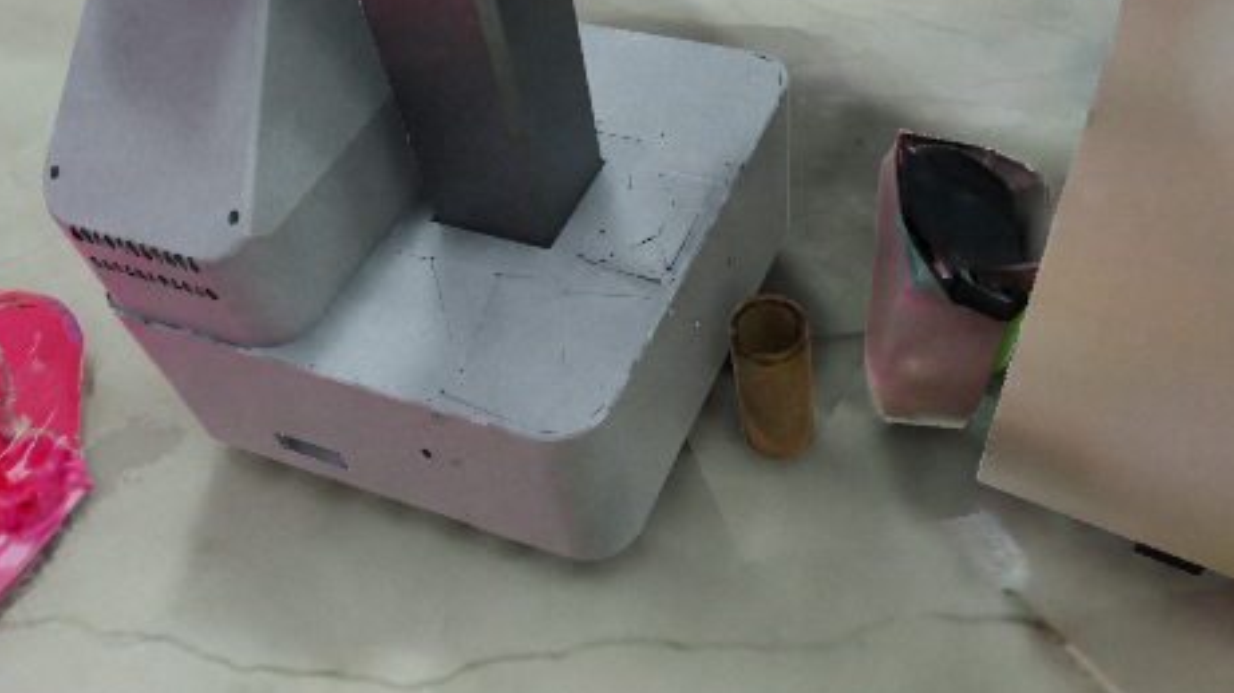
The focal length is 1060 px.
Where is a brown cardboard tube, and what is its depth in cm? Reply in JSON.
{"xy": [788, 402], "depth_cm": 100.0}
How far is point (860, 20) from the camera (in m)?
1.470
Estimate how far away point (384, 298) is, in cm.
91.0
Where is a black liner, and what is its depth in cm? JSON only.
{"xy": [940, 215], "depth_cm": 84.8}
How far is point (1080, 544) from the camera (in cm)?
98.3
